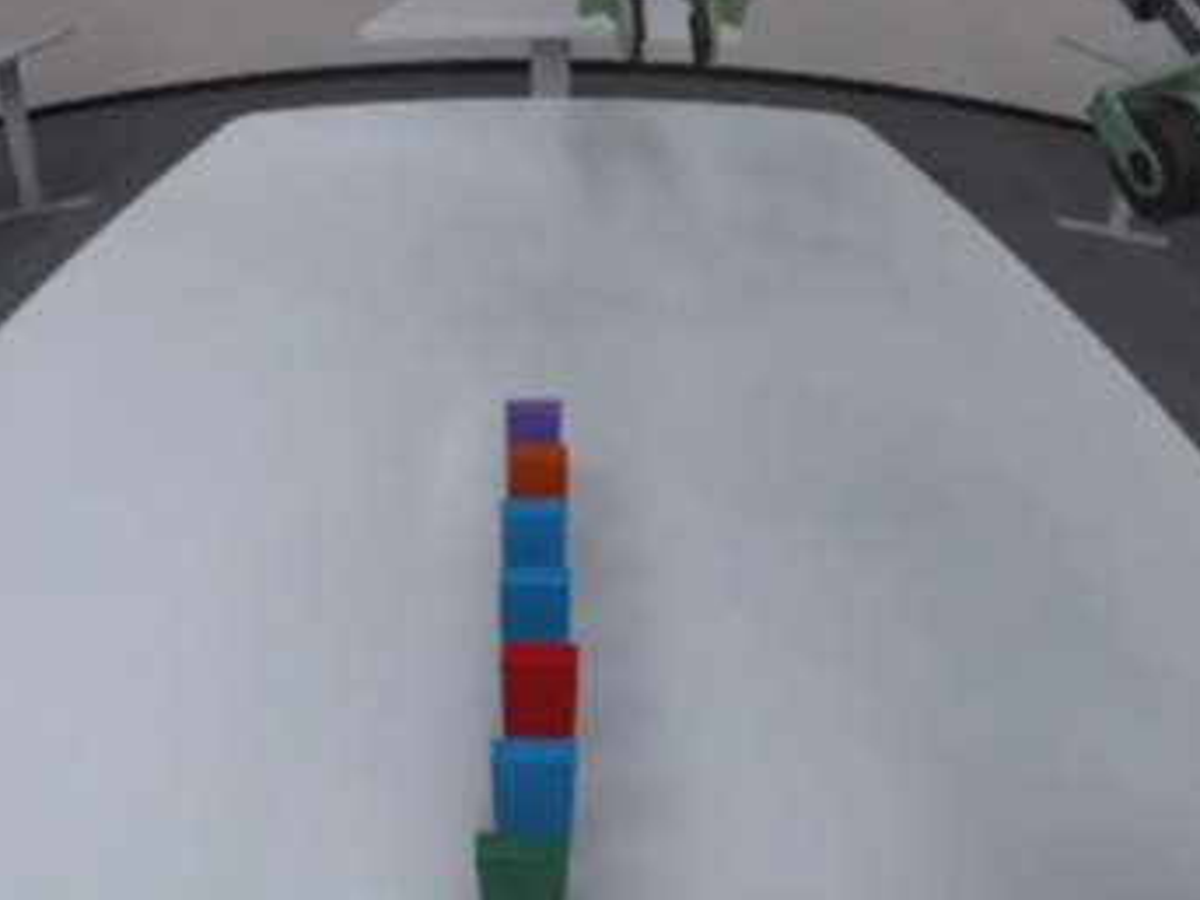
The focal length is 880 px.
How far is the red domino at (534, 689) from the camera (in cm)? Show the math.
Real size ≈ 2.0 cm
Opposite edges: (501, 689), (577, 689)
Size in the image = 577 - 501 = 76 px
Depth = focal length · real size / size in the image = 880 · 2.0 / 76 = 23.2 cm
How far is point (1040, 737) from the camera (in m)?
0.257
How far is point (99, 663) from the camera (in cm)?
27.9
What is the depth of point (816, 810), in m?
0.240
